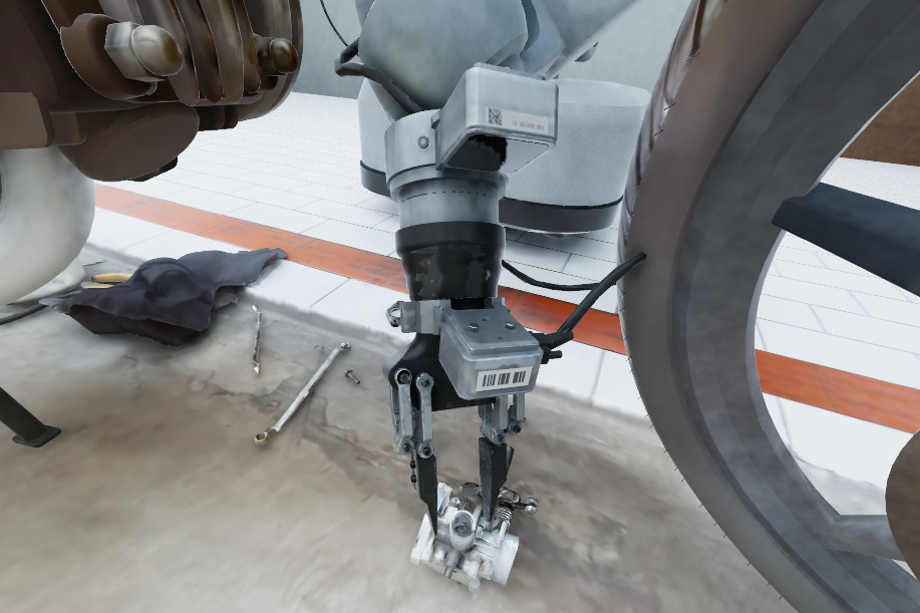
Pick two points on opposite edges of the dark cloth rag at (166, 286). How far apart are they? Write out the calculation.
Real size: about 13.0 cm
Endpoints: (156, 257), (186, 340)
Size in pixels = sqrt((186 - 156)^2 + (340 - 257)^2) = 88 px
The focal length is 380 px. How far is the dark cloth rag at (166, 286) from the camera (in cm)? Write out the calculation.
Distance = focal length * real size / size in pixels = 380 * 13.0 / 88 = 56.1 cm
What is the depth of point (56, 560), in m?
0.316
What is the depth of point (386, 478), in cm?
39.7
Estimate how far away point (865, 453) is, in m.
0.402
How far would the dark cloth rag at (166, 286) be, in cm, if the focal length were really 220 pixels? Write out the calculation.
Distance = focal length * real size / size in pixels = 220 * 13.0 / 88 = 32.5 cm
